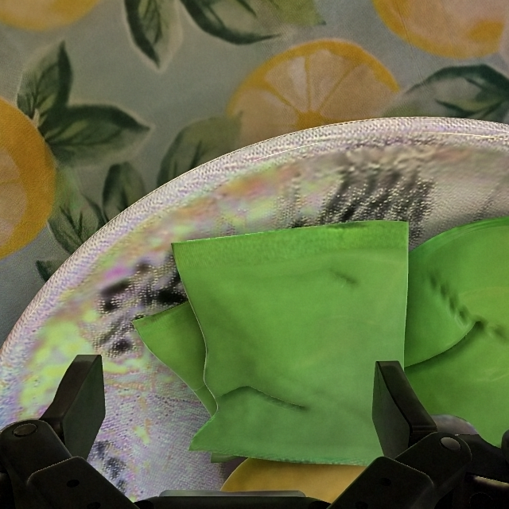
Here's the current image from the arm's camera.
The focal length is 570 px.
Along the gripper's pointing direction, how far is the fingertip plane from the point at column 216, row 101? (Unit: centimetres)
8.2 centimetres.
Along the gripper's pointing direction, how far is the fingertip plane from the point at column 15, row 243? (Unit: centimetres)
8.2 centimetres.
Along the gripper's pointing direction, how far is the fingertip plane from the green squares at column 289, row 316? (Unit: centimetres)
2.1 centimetres.
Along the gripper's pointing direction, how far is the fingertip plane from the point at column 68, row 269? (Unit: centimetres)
1.2 centimetres.
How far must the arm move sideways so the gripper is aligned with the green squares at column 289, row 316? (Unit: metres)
Right: 0.018 metres.
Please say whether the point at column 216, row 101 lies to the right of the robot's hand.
No.
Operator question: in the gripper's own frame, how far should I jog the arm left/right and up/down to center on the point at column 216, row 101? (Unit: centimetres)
Left: 1.1 centimetres and up: 8.7 centimetres.
